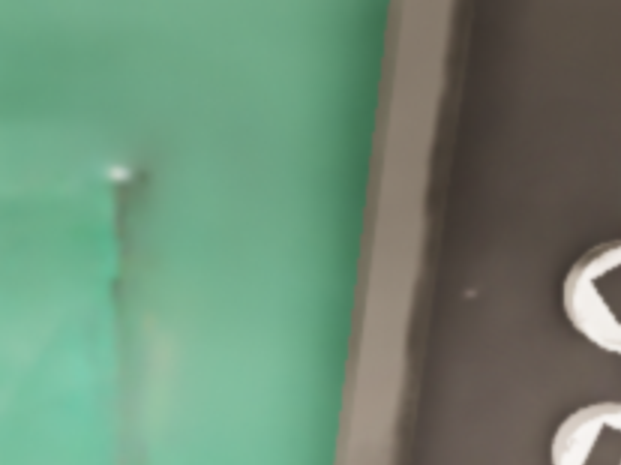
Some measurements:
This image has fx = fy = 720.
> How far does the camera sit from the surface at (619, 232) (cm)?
Approximately 18.0 cm.
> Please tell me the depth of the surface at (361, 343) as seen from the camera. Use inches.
The surface at (361, 343) sits about 6.7 in away.
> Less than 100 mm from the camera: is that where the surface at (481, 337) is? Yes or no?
no
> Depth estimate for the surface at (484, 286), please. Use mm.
180 mm or so.
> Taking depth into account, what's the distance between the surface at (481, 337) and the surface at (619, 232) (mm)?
approx 38 mm
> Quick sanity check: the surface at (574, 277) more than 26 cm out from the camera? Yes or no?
no
